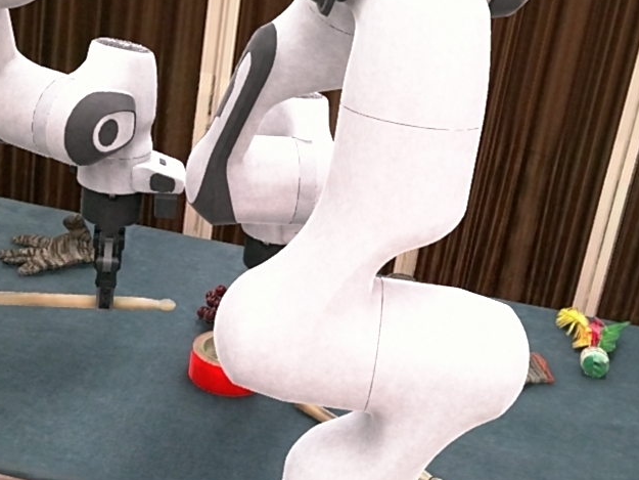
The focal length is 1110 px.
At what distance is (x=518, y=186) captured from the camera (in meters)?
2.139

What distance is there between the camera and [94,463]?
126.8 cm

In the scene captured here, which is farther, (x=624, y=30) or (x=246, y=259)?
(x=624, y=30)

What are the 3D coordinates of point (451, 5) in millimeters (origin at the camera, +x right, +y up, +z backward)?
(94, 167, -785)

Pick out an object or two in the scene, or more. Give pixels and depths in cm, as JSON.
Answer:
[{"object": "colourful feather shuttlecock", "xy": [604, 344], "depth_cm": 168.2}, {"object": "knit glove", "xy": [64, 253], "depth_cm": 172.4}]

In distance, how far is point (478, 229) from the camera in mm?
2248

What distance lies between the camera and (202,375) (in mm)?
1439

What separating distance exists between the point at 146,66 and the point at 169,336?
0.431 metres

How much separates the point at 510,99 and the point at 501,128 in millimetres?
64

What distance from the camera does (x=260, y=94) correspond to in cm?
107.4

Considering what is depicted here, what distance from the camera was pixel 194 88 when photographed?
2039mm

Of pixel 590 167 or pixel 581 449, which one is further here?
pixel 590 167

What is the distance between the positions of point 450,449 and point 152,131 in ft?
3.149

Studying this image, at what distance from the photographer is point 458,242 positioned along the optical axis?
2308mm

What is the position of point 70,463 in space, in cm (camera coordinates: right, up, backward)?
(-28.3, -25.3, -126.1)

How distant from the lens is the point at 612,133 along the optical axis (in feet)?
6.309

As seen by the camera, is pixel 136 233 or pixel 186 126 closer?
pixel 136 233

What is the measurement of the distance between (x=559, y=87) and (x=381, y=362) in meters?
1.287
